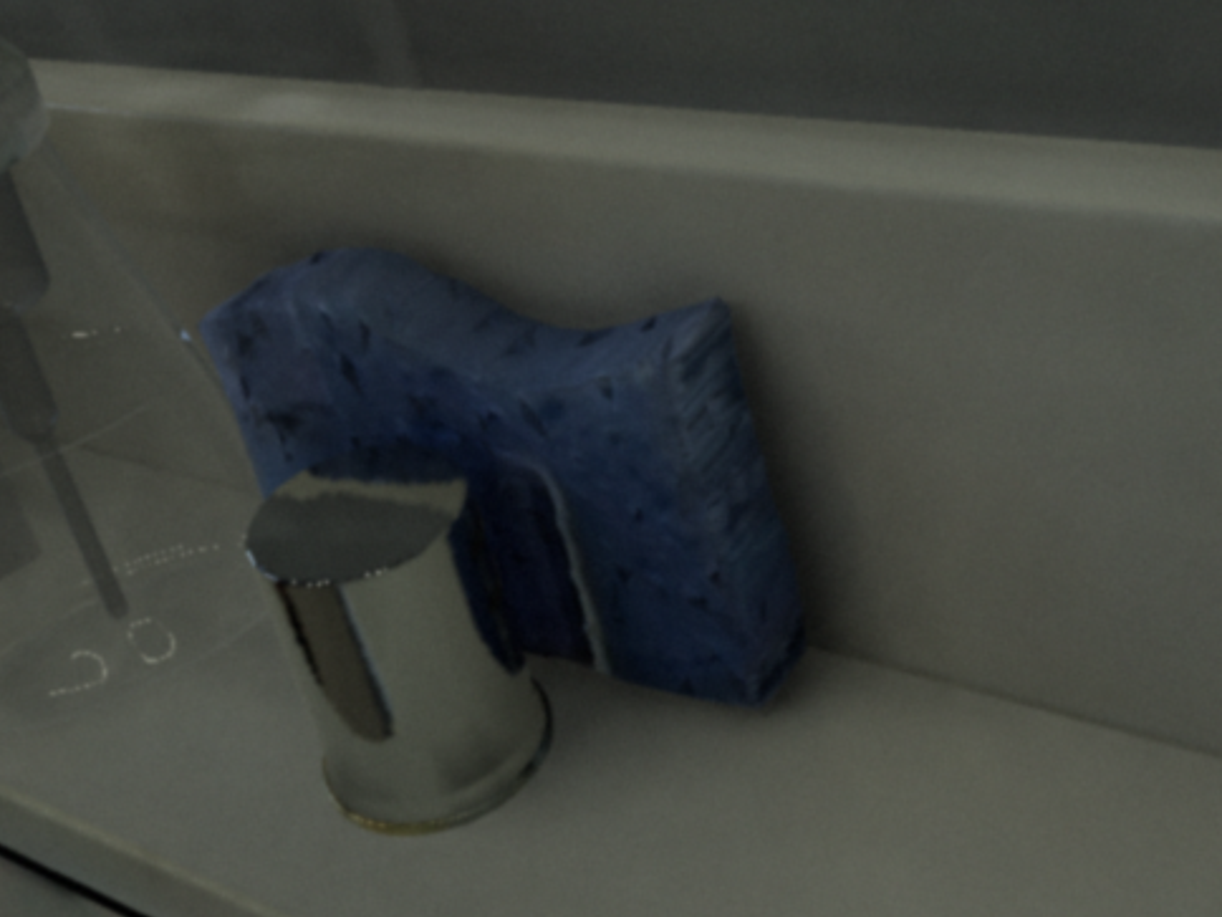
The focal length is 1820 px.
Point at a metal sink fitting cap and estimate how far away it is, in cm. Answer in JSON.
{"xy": [422, 615], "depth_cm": 30.3}
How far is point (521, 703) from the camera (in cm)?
32.7
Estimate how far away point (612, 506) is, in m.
0.319
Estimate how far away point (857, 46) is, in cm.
28.4
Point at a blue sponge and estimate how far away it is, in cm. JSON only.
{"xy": [622, 559], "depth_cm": 32.5}
